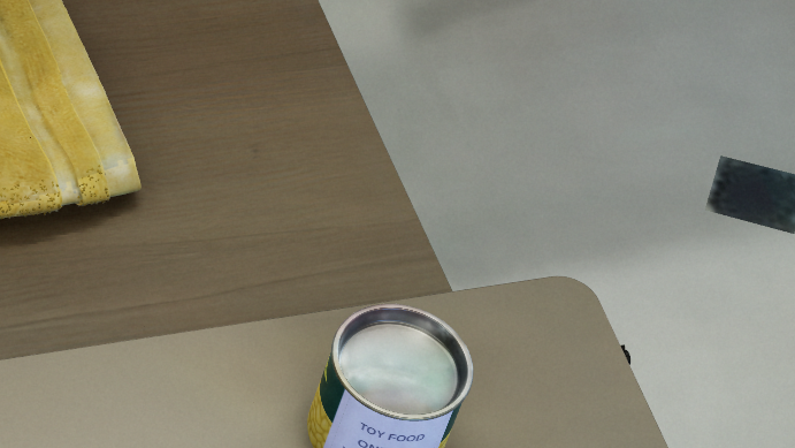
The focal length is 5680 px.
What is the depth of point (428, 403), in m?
2.58
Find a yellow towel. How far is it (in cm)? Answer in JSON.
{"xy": [1, 128], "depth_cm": 284.1}
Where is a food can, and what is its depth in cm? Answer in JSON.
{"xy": [394, 402], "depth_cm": 257.9}
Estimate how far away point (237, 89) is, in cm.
292.6
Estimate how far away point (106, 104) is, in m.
2.86
